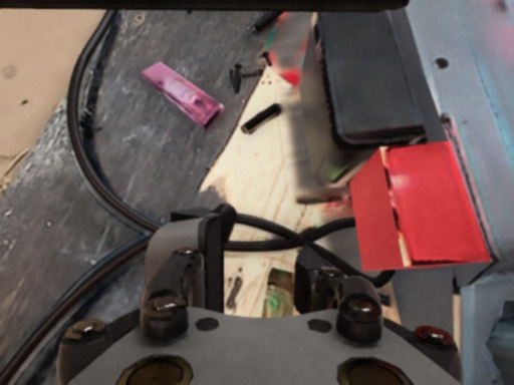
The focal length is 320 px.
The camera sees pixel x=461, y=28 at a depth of 15 centimetres.
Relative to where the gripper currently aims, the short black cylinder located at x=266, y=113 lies 0 centimetres right and 8 centimetres up.
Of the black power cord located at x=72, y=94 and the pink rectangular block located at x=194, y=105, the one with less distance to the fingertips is the pink rectangular block.
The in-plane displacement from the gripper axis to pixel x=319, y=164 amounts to 3 centimetres right and 5 centimetres up.
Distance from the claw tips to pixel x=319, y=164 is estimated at 6 centimetres.
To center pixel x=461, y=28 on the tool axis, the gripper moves 9 centimetres right and 11 centimetres up.
